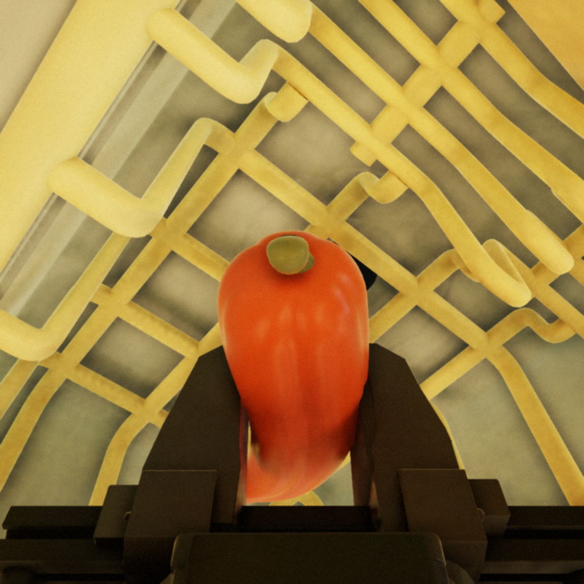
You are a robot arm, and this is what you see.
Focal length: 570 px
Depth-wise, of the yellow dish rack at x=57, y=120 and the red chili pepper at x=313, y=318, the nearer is the yellow dish rack.
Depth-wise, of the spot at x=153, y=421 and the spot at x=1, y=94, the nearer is the spot at x=1, y=94.
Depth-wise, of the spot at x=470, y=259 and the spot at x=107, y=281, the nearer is the spot at x=470, y=259.
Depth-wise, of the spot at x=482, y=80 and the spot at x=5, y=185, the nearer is the spot at x=5, y=185.
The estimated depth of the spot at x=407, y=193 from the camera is 13.2 cm.
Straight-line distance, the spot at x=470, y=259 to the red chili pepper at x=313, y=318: 2.7 cm.
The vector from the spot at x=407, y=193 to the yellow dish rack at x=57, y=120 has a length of 8.8 cm.
